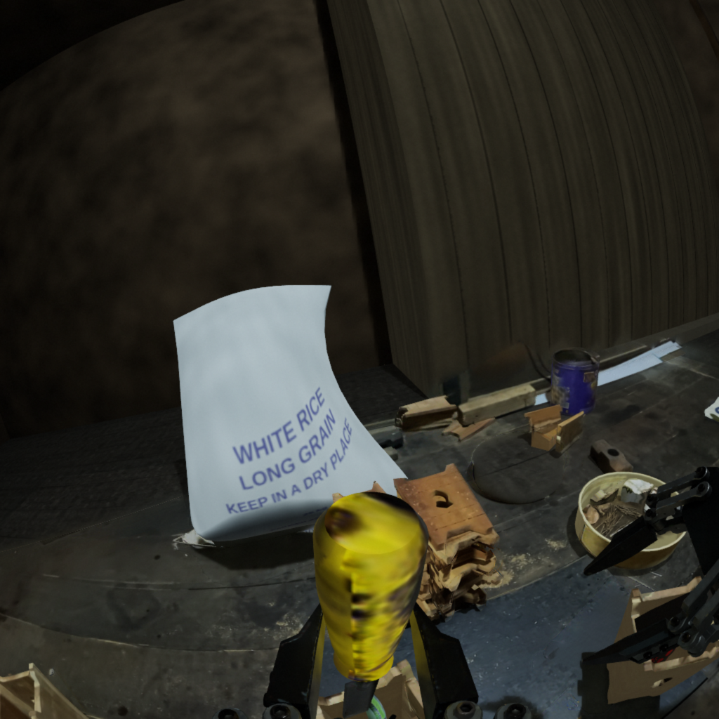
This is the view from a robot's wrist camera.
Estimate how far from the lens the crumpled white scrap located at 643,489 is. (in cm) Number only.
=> 53.7
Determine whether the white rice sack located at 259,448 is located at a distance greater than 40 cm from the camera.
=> yes
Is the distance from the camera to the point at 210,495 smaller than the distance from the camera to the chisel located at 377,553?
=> no
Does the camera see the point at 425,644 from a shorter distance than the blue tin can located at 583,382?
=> yes
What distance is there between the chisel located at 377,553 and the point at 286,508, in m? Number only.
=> 0.482
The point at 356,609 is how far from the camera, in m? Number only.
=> 0.089
